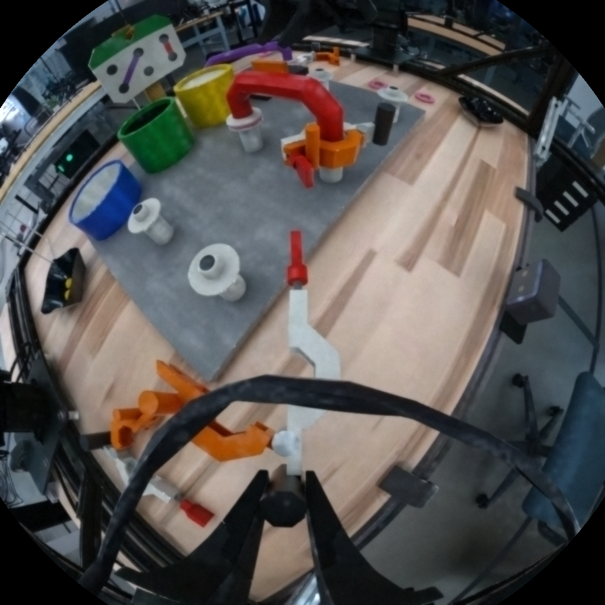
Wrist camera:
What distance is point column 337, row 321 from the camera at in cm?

20.1

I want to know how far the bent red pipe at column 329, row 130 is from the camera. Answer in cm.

16.5

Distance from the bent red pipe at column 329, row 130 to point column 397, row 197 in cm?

10.7

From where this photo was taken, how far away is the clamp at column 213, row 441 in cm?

9.7

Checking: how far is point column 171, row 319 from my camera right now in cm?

20.1

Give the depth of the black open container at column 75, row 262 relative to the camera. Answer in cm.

22.0

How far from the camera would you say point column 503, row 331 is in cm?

18.0

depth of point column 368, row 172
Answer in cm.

22.7

